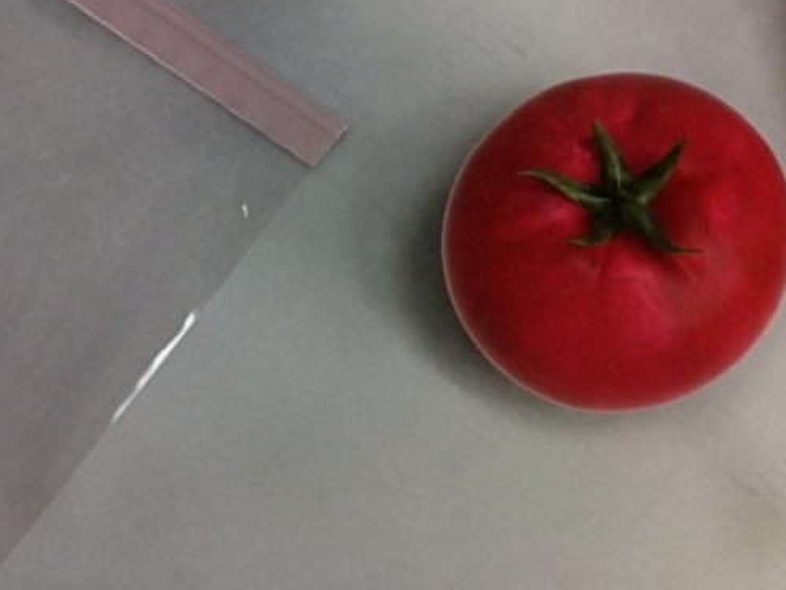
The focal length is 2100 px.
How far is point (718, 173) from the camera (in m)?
0.47
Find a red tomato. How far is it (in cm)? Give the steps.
Location: (613, 284)
Opposite edges: (495, 365), (744, 116)
Size in the image = √((744 - 495)² + (365 - 116)²) = 352 px
Real size ≈ 8.1 cm
Depth = focal length · real size / size in the image = 2100 · 8.1 / 352 = 48.3 cm
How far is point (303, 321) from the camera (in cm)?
52.8
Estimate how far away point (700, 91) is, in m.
0.49
